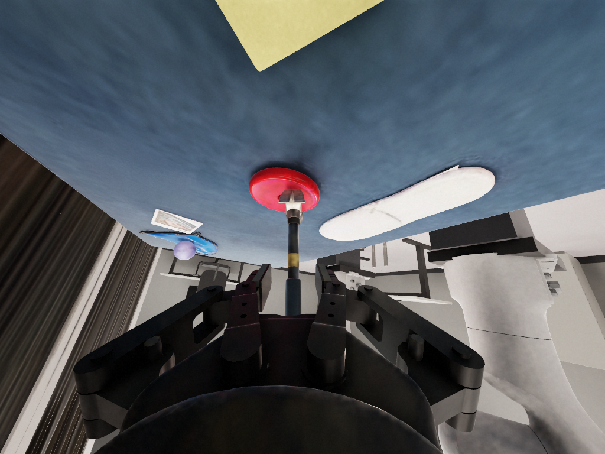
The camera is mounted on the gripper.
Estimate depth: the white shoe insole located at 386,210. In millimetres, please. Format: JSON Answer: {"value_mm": 260}
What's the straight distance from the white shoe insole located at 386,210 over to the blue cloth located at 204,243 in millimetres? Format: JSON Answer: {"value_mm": 557}
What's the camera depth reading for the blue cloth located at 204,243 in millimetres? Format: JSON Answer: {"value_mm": 586}
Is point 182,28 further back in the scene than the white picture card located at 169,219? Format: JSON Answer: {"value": false}
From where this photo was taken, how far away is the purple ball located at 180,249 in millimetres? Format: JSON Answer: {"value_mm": 555}
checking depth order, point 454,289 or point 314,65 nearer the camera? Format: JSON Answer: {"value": "point 314,65"}
